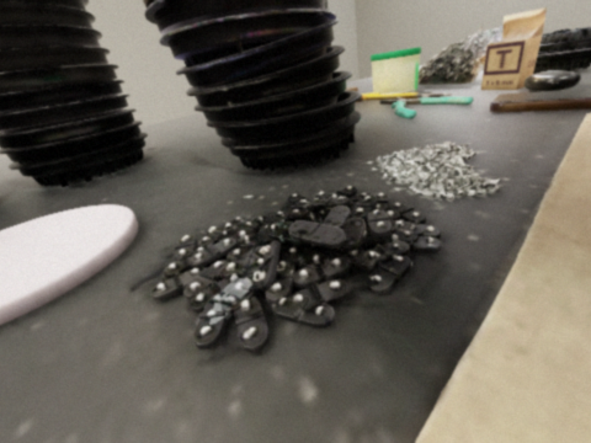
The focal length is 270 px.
viewer distance to point 489,315 - 7.5 cm
point 392,291 range from camera - 9.9 cm
3D dist point 488,37 to point 47,335 - 70.0 cm
more distant of point 385,340 / point 47,335 - point 47,335
point 11,43 distance from lens - 25.4 cm
point 488,37 z distance from camera - 47.9 cm
viewer distance to point 536,316 - 7.1 cm
